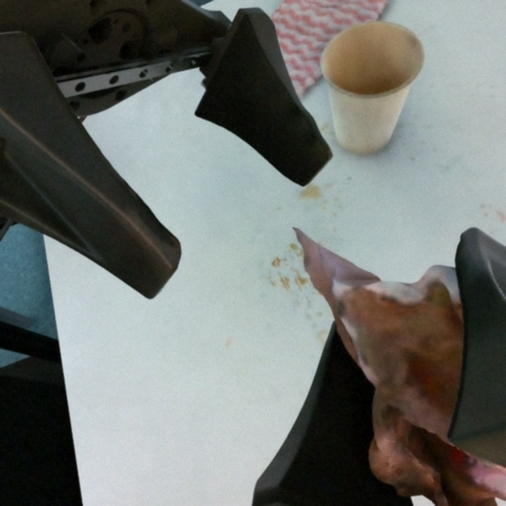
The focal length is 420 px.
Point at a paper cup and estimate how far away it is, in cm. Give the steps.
Position in the image: (374, 99)
Edge pixels: (320, 64), (404, 101)
Size in the image = sqrt((404 - 320)^2 + (101 - 64)^2) = 92 px
True size ≈ 7.1 cm
Depth = focal length * true size / size in the image = 420 * 7.1 / 92 = 32.4 cm
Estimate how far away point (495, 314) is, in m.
0.10
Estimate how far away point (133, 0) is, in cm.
14.9
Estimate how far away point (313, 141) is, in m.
0.18
